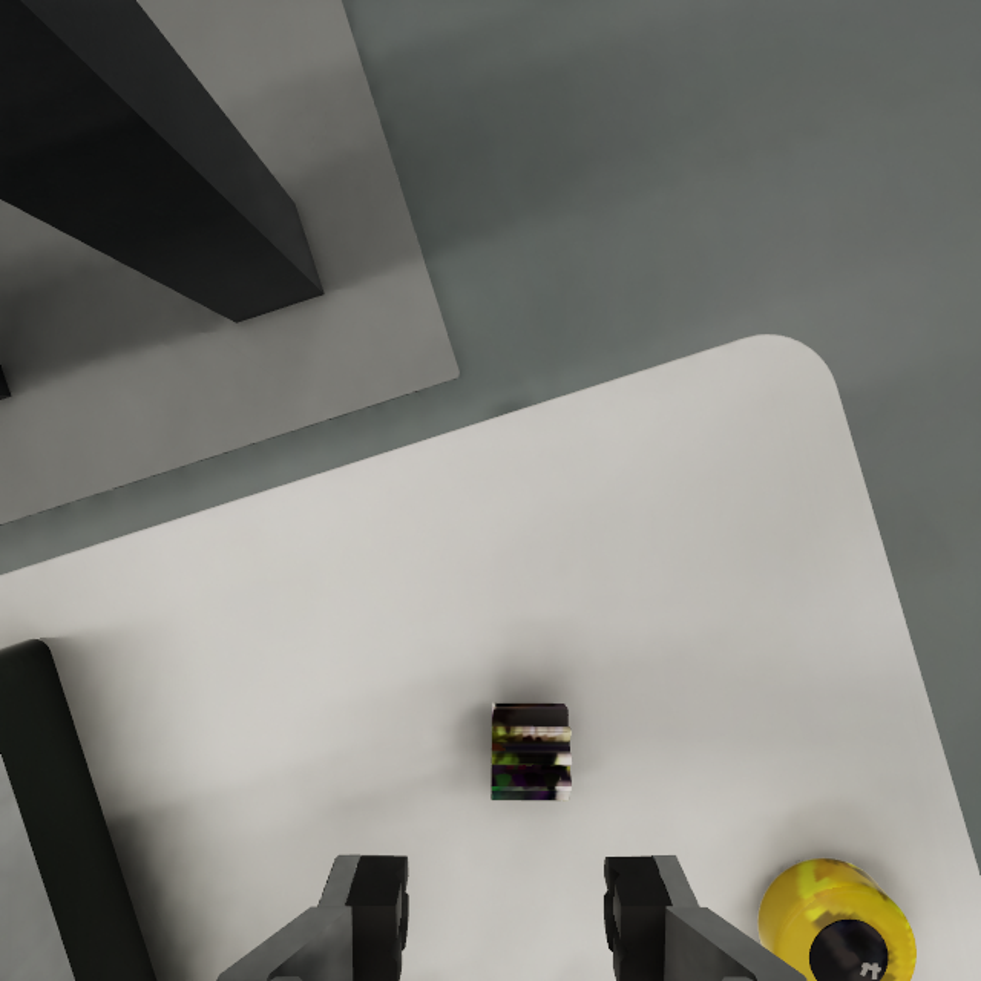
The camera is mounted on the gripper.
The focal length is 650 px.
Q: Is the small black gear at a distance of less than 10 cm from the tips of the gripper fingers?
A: yes
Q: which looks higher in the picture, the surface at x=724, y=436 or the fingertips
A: the surface at x=724, y=436
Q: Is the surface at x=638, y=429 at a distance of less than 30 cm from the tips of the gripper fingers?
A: yes
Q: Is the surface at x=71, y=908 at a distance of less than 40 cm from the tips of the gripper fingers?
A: yes
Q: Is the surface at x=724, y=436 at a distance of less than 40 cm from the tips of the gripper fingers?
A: yes
